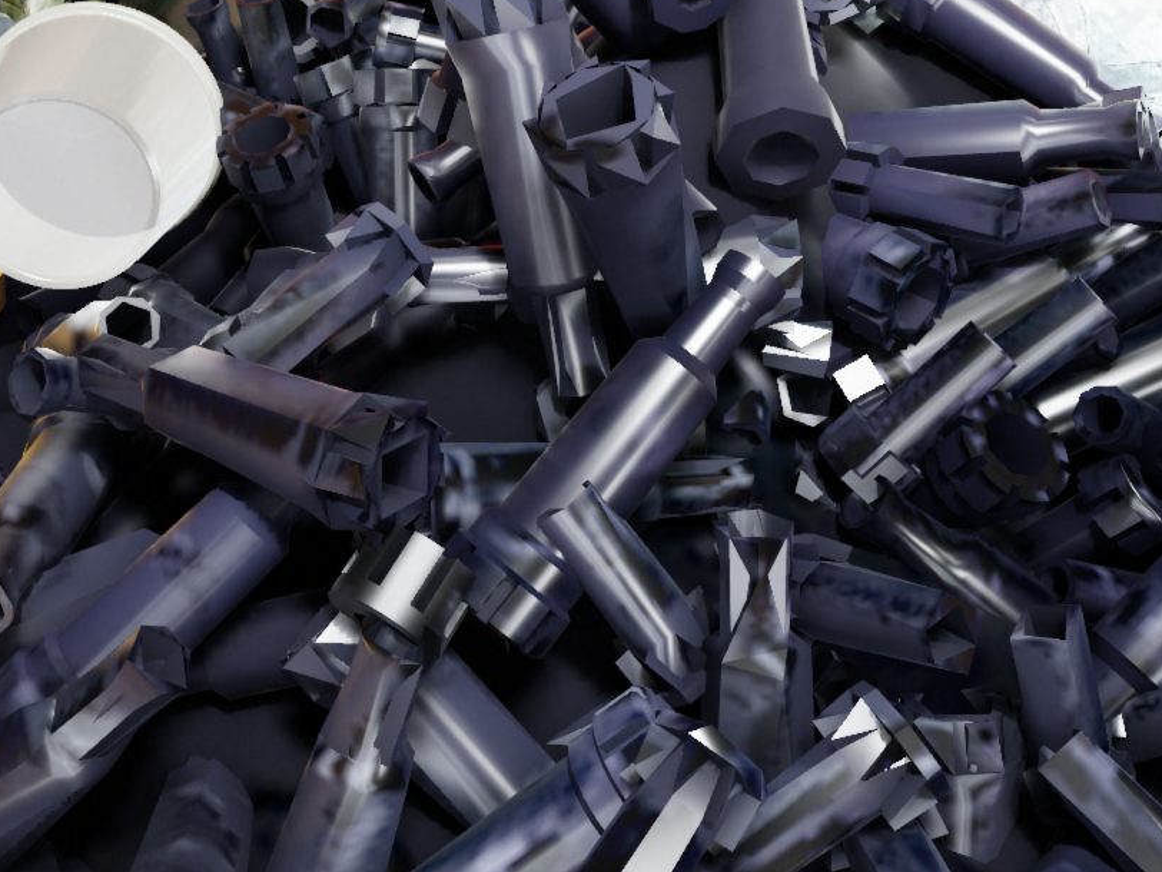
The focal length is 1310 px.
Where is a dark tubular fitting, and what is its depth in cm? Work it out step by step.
Pixel: (503, 544)
Opposite edges: (480, 618), (759, 263)
Span in pixels = sqrt((759 - 480)**2 + (618 - 263)**2) = 452 px
True span ~ 7.5 cm
Distance from the camera = focal length * true span / span in pixels = 1310 * 7.5 / 452 = 21.7 cm
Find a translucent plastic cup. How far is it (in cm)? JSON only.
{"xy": [126, 99], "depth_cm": 29.2}
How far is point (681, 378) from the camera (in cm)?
21.9
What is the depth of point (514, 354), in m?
0.260
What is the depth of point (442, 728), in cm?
21.6
